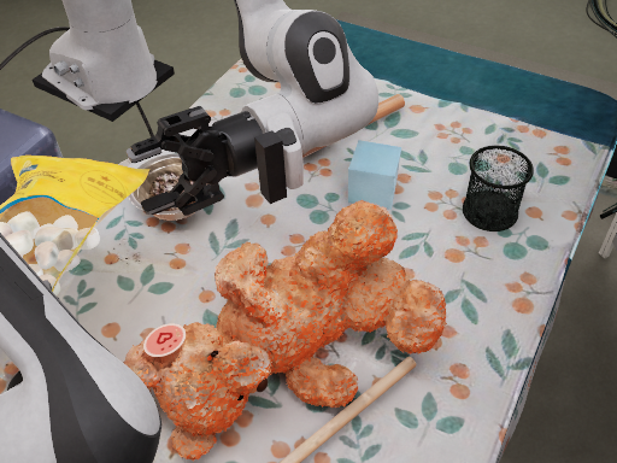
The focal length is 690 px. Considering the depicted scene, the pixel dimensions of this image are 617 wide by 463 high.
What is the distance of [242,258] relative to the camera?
827 millimetres

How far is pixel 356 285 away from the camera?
84.8cm

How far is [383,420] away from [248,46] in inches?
20.46

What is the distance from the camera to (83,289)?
98.6 centimetres

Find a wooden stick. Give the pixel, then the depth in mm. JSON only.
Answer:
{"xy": [363, 405], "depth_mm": 839}

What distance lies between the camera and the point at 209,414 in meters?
0.768

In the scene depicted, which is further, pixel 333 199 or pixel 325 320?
pixel 333 199

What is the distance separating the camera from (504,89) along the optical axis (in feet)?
4.204

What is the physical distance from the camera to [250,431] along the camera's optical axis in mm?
835

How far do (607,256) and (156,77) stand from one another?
4.408 ft

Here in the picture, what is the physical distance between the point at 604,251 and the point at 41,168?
5.208 ft

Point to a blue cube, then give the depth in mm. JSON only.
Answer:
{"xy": [381, 164], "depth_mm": 1046}

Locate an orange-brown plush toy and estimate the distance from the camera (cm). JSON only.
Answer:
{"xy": [352, 287], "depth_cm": 85.0}

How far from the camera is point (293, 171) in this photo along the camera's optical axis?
2.795ft

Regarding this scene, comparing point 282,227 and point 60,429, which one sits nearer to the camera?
point 60,429

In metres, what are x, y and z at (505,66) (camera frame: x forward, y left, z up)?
(1.330, -0.377, 0.315)

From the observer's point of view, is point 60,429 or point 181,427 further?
point 181,427

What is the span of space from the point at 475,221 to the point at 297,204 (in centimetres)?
27.4

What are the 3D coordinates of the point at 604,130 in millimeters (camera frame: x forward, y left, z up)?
(1197, -510, 173)

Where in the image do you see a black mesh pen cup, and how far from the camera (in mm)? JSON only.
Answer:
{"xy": [500, 214], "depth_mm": 1017}

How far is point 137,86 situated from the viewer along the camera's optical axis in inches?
49.50
